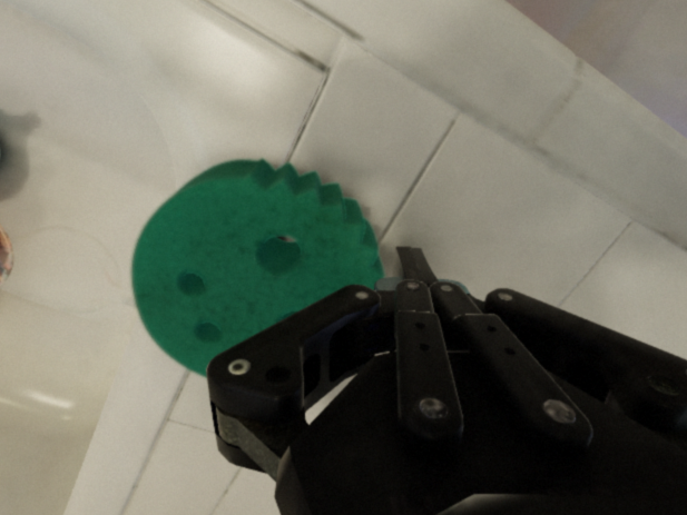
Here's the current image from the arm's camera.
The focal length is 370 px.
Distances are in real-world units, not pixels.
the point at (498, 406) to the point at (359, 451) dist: 34 mm
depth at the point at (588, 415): 80 mm
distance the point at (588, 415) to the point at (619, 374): 21 mm
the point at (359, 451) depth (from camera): 70 mm
